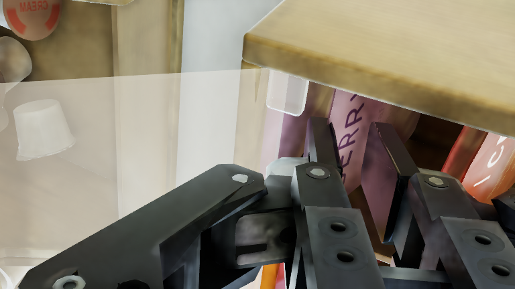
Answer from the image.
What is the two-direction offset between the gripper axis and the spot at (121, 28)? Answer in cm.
left by 8.6 cm / up by 2.4 cm
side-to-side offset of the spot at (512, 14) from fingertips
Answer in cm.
right by 5.3 cm
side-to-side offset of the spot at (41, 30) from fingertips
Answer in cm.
left by 14.1 cm
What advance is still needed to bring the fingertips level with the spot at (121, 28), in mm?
approx. 65 mm
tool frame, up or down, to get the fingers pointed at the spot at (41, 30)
up
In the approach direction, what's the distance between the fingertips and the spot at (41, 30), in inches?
approx. 4.5 in
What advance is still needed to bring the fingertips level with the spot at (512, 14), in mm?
approx. 19 mm
